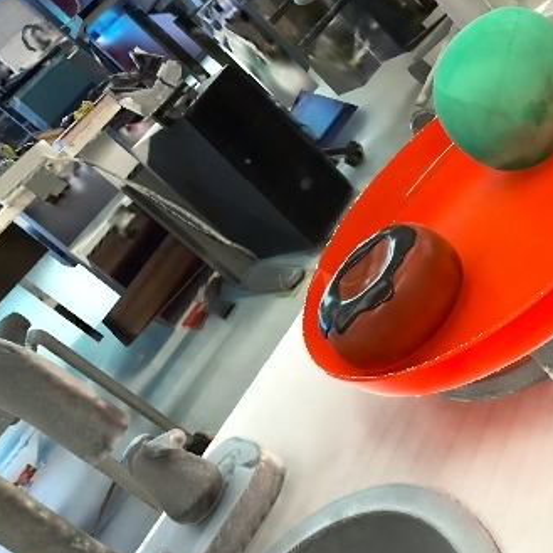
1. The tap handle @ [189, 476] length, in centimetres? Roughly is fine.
4 cm
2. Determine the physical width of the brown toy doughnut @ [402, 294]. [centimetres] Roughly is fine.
6 cm
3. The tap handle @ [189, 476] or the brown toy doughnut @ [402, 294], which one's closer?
the brown toy doughnut
